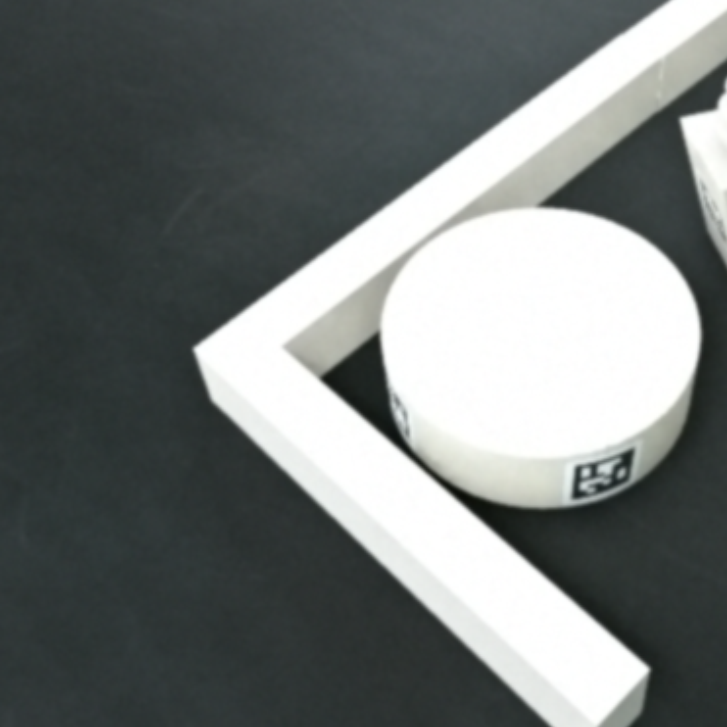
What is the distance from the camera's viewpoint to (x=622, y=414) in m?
0.340

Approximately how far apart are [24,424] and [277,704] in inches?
5.33

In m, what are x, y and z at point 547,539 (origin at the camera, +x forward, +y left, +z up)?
(0.353, -0.055, -0.053)

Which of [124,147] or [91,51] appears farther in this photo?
[91,51]

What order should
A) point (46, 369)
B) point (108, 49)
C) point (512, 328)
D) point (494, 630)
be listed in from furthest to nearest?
point (108, 49) > point (46, 369) > point (512, 328) > point (494, 630)

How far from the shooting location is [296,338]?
374 millimetres

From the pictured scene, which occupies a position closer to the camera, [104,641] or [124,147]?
[104,641]

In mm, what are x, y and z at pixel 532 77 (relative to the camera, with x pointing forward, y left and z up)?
(480, -71, 120)

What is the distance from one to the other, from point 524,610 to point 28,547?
159 mm

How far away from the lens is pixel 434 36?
0.503 meters

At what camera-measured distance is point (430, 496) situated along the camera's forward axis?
0.333 m

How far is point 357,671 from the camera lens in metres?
0.336

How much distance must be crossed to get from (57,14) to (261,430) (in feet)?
0.912

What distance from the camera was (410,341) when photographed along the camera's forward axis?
1.195 feet

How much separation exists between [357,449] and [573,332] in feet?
0.252

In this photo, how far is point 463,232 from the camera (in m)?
0.390

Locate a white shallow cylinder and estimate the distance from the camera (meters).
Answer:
(573, 324), 0.361 meters

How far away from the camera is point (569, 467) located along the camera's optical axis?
13.35 inches
